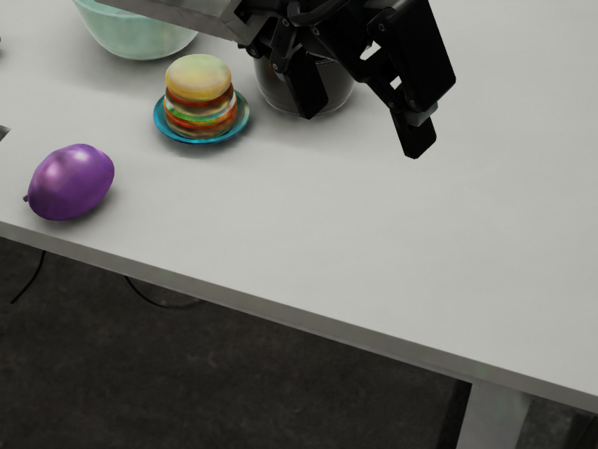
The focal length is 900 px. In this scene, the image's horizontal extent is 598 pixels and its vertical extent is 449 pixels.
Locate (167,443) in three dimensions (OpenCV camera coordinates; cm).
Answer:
(-22.7, 37.8, 154.7)

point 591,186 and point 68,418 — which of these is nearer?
point 591,186

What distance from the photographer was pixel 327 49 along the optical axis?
49.1cm

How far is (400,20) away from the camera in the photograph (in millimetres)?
444

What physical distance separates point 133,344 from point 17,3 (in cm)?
79.0

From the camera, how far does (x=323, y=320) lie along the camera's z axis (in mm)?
755

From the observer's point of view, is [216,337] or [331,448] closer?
[331,448]

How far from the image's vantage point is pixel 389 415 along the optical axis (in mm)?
1580

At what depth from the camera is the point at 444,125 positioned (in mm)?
909

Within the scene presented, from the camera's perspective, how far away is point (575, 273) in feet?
2.553

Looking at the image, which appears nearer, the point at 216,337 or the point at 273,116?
the point at 273,116

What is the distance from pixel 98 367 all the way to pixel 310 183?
935 mm

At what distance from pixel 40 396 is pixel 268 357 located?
419 mm

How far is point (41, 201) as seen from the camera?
0.793 m

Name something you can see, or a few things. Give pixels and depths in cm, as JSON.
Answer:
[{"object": "purple fruit", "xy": [62, 172], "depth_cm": 78.5}]

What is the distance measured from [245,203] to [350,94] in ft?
0.618

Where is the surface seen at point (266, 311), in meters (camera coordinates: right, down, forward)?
(-0.028, 0.076, 0.778)

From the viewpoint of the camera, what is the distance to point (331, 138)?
0.898 metres
